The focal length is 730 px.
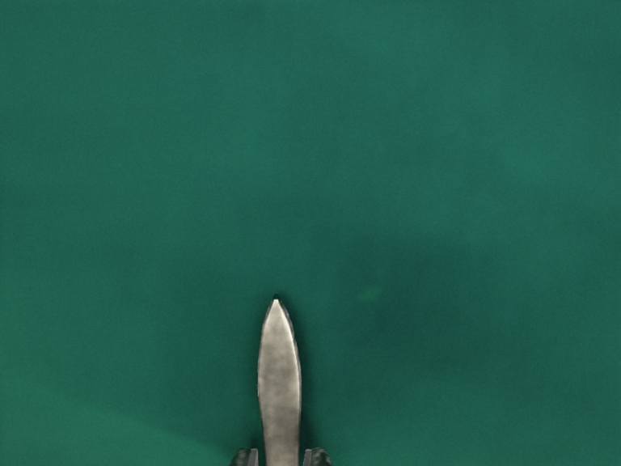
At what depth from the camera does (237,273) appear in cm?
12.9

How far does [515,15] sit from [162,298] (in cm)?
7.5

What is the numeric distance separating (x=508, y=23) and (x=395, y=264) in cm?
4.4

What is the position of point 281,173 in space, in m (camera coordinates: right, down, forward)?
(-0.005, -0.010, 0.119)

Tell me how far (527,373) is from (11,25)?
0.108 metres

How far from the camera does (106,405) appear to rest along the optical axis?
5.70 inches

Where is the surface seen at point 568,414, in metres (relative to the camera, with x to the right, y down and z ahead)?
(0.051, 0.036, 0.145)

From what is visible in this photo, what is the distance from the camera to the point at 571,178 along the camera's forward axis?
0.390 feet

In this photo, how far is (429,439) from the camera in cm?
14.9

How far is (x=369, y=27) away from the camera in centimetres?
10.6

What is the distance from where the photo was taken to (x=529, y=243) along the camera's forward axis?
125mm

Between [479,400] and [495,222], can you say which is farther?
[479,400]

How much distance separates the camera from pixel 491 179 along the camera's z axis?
119 millimetres

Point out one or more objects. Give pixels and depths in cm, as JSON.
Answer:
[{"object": "silver tweezers", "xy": [275, 428], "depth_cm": 14.1}]

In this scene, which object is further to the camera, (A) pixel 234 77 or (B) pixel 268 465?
(B) pixel 268 465

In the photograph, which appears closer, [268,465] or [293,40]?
[293,40]

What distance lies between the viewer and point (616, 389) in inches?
5.58

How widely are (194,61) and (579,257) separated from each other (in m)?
0.073
